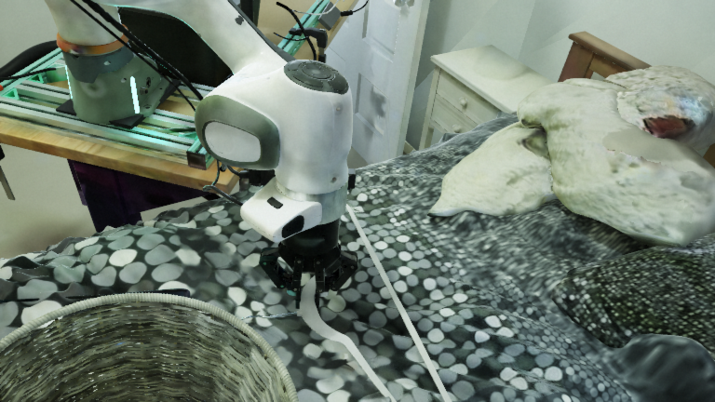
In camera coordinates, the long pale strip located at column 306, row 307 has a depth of 28.6in.
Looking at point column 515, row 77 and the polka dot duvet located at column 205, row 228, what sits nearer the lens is the polka dot duvet located at column 205, row 228.
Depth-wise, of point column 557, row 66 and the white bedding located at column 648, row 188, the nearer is the white bedding located at column 648, row 188.
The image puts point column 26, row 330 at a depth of 17.7in.
